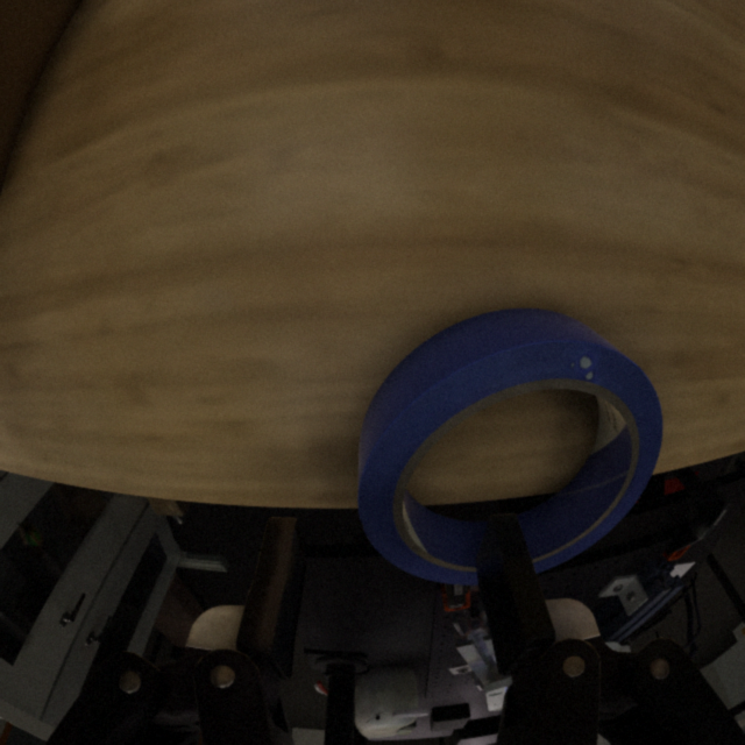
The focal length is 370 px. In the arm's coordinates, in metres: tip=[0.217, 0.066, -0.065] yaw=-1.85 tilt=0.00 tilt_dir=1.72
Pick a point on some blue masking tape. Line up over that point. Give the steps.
Blue masking tape: pixel (539, 359)
Spot straight below the gripper: (391, 506)
Offset right in the picture ≈ 0.034 m
Offset up in the picture ≈ 0.047 m
Picture right, in the arm's axes = (cos(yaw), sin(yaw)) = (cos(-1.85), sin(-1.85)) = (-0.276, -0.961)
Picture up, in the arm's axes = (-sin(yaw), cos(yaw)) = (0.961, -0.276)
Move = offset right × picture right + offset up × picture up = 0.034 × (-0.276, -0.961) + 0.047 × (0.961, -0.276) = (0.036, -0.046) m
Goal = tip + move = (0.217, 0.066) + (0.036, -0.046) = (0.253, 0.020) m
Distance to move = √(0.036² + (-0.046)²) = 0.058 m
Lined up to begin with (within 0.02 m)? 0.058 ≥ 0.02, so no
